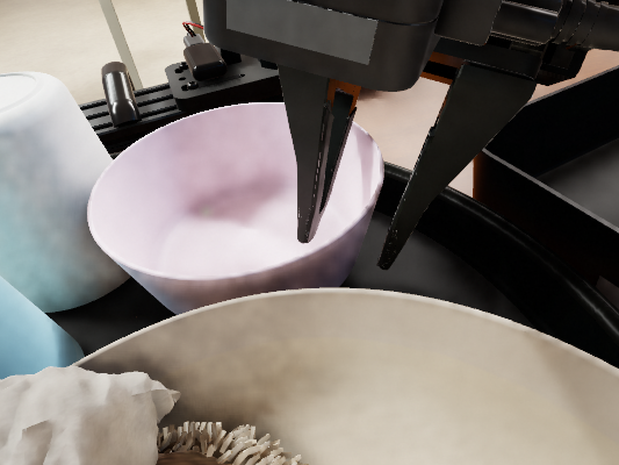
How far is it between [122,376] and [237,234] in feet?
0.360

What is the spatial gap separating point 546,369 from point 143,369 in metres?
0.112

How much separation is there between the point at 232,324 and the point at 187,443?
1.37 inches

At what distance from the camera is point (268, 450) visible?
0.127 meters

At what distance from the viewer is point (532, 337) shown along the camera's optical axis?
0.105 metres

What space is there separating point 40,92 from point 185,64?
0.600ft

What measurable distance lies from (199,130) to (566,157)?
201 millimetres

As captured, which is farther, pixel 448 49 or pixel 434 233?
pixel 434 233

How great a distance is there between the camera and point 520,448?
0.375 feet

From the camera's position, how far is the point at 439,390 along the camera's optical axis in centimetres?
12.6

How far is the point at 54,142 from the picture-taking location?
0.163m

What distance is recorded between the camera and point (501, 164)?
0.177 m

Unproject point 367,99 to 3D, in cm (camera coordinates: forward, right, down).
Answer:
(32.9, 4.4, -10.1)

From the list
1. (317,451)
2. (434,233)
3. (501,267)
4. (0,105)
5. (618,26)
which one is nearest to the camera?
(618,26)

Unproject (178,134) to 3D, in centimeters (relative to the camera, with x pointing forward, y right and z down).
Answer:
(21.5, -6.6, -4.9)

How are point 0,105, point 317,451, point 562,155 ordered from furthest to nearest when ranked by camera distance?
point 562,155 → point 0,105 → point 317,451

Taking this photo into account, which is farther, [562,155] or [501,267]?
[562,155]

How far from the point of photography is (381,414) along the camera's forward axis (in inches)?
5.24

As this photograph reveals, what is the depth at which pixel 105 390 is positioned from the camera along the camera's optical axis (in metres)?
0.105

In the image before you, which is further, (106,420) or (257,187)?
(257,187)

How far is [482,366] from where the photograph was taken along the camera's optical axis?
0.384 feet

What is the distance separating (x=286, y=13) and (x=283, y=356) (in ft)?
0.334

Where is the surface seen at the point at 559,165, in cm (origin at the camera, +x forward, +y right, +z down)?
(24.0, 13.8, -3.7)
